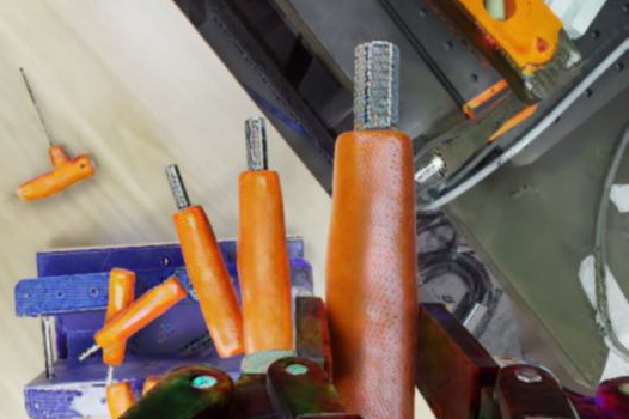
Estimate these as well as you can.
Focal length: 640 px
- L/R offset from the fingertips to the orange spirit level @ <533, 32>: right: 12.9 cm
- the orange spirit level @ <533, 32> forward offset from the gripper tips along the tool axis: 22.5 cm
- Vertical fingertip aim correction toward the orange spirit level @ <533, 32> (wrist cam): up
